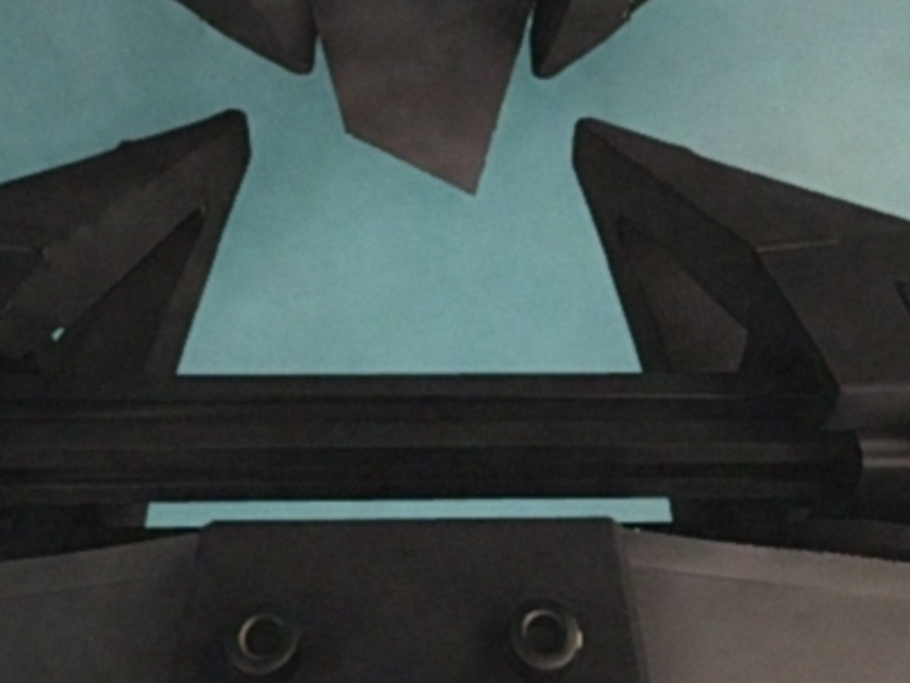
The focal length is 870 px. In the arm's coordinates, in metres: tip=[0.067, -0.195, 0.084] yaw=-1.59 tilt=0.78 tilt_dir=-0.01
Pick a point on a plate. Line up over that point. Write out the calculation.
Plate: pixel (393, 5)
Where the gripper would land: (413, 139)
Offset right in the picture ≈ -0.004 m
Offset up in the picture ≈ 0.027 m
Picture right, in the arm's axes = (cos(yaw), sin(yaw)) = (cos(-1.59), sin(-1.59)) = (-0.019, -1.000)
Picture up, in the arm's axes = (-sin(yaw), cos(yaw)) = (1.000, -0.019)
Move = offset right × picture right + offset up × picture up = -0.004 × (-0.019, -1.000) + 0.027 × (1.000, -0.019) = (0.027, 0.003) m
Goal = tip + move = (0.067, -0.195) + (0.027, 0.003) = (0.094, -0.192) m
Distance to move = √(0.027² + 0.003²) = 0.027 m
Lined up before the move (within 0.02 m)? 0.027 ≥ 0.02, so no
